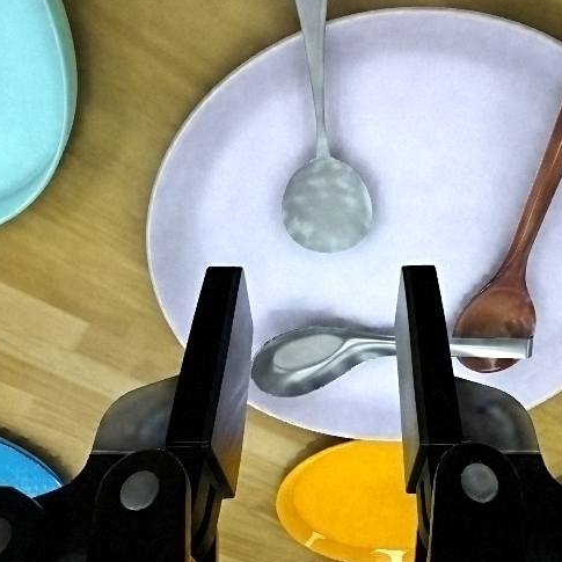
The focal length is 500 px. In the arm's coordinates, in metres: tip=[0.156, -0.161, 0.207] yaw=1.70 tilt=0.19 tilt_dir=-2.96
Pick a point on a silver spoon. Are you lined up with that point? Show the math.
Silver spoon: pixel (331, 188)
Where the gripper would land: (335, 105)
Gap right in the image ≈ -0.002 m
Gap up in the image ≈ -0.038 m
Image right, in the arm's axes = (cos(yaw), sin(yaw)) = (cos(1.70), sin(1.70)) = (-0.129, 0.992)
Image up, in the arm's axes = (-sin(yaw), cos(yaw)) = (-0.992, -0.129)
Move = gap right * image right + gap up * image up = -0.002 * (-0.129, 0.992) + (-0.038) * (-0.992, -0.129) = (0.038, 0.003) m
Goal = tip + move = (0.156, -0.161) + (0.038, 0.003) = (0.194, -0.158) m
Distance to move = sqrt(0.038^2 + 0.003^2) = 0.038 m
Lined up (within 0.02 m)? 0.038 >= 0.02, so no
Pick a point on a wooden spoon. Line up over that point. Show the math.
Wooden spoon: pixel (501, 306)
Where the gripper would land: (335, 105)
Gap right in the image ≈ 0.090 m
Gap up in the image ≈ -0.108 m
Image right, in the arm's axes = (cos(yaw), sin(yaw)) = (cos(1.70), sin(1.70)) = (-0.129, 0.992)
Image up, in the arm's axes = (-sin(yaw), cos(yaw)) = (-0.992, -0.129)
Move = gap right * image right + gap up * image up = 0.090 * (-0.129, 0.992) + (-0.108) * (-0.992, -0.129) = (0.096, 0.103) m
Goal = tip + move = (0.156, -0.161) + (0.096, 0.103) = (0.252, -0.058) m
Distance to move = sqrt(0.096^2 + 0.103^2) = 0.141 m
Lined up before moving (within 0.02 m)? 0.141 >= 0.02, so no
